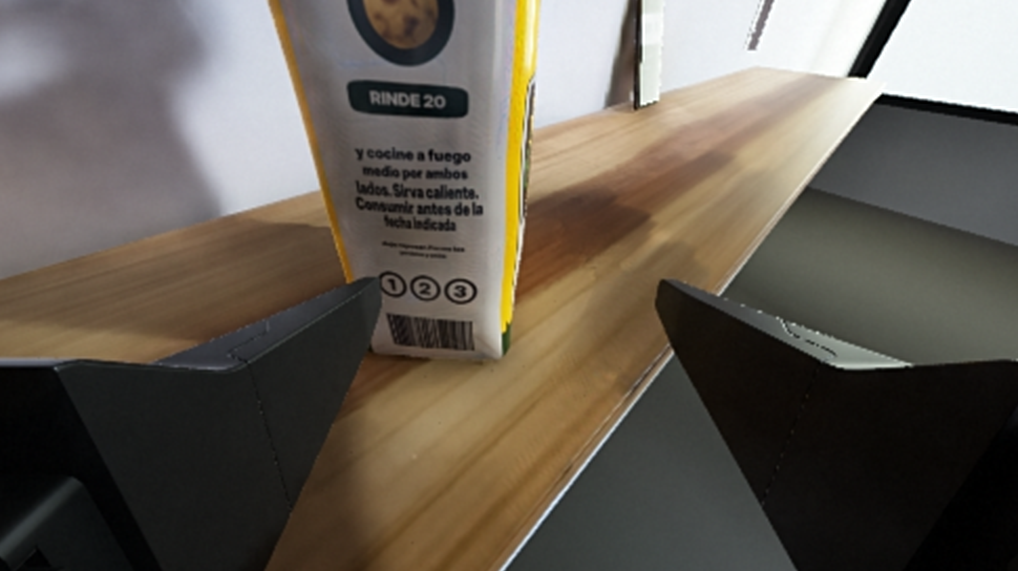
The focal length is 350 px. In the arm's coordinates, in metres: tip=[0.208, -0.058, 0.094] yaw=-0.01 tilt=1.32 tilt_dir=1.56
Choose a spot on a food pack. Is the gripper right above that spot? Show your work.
Food pack: at (395, 76)
Where the gripper would land: (512, 409)
Gap right in the picture: about -0.037 m
Gap up in the picture: about 0.025 m
Picture right, in the arm's axes = (cos(yaw), sin(yaw)) = (cos(-0.01), sin(-0.01)) = (1.000, -0.010)
Picture up, in the arm's axes = (-sin(yaw), cos(yaw)) = (0.010, 1.000)
Move = gap right * picture right + gap up * picture up = -0.037 * (1.000, -0.010) + 0.025 * (0.010, 1.000) = (-0.037, 0.025) m
New position = tip + move = (0.208, -0.058) + (-0.037, 0.025) = (0.171, -0.033) m
Length of the move = sqrt((-0.037)^2 + 0.025^2) = 0.045 m
Lined up (within 0.02 m)? 0.045 >= 0.02, so no
